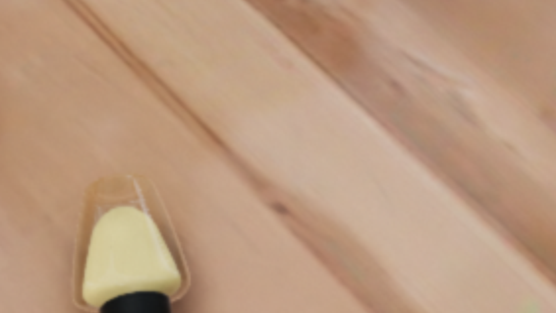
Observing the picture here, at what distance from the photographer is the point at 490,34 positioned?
0.898 feet

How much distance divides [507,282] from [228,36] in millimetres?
109

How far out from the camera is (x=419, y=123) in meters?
0.25

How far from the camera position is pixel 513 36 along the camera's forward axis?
276 mm

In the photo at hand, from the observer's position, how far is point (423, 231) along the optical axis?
8.89 inches

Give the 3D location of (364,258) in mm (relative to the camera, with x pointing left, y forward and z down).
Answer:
(-23, 217, 27)

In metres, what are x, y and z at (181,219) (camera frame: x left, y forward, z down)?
(0.025, 0.210, 0.016)

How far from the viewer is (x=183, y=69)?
0.23 m

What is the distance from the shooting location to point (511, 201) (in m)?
0.24

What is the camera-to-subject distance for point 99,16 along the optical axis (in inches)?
9.37

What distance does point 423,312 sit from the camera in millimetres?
213

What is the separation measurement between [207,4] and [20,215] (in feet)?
0.30

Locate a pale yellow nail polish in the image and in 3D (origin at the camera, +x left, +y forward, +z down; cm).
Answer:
(126,260), at (3.4, 18.1, 2.3)
